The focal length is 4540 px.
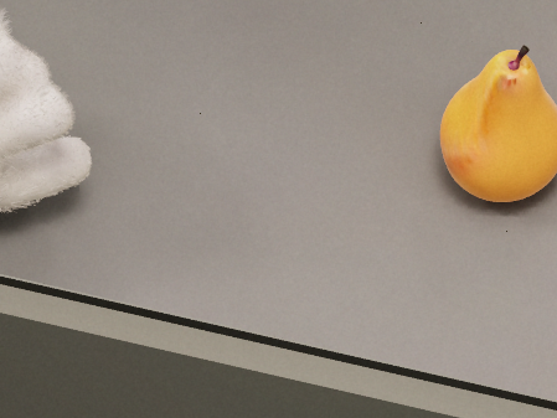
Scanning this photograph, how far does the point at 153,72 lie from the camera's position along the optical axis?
8.669ft

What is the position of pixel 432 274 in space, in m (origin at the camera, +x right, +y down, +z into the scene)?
(0.087, 0.037, 2.556)

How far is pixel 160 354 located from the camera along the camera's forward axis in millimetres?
1950

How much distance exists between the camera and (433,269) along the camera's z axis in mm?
2558

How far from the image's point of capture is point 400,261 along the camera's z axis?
8.407ft

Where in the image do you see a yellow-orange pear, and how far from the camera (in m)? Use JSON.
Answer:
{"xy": [488, 119], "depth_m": 2.534}

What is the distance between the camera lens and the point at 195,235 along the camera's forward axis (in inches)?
101.46

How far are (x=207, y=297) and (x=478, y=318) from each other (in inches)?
6.00

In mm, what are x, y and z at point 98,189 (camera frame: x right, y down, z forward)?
(-103, -11, 2597)

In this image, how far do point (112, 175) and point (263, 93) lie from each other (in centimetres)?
10.3

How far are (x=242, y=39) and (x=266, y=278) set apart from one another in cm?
16.9

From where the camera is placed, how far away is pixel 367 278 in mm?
2556

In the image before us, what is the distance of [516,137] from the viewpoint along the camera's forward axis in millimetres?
2536

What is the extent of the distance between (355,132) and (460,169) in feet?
0.289

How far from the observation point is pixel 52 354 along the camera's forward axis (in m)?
1.976
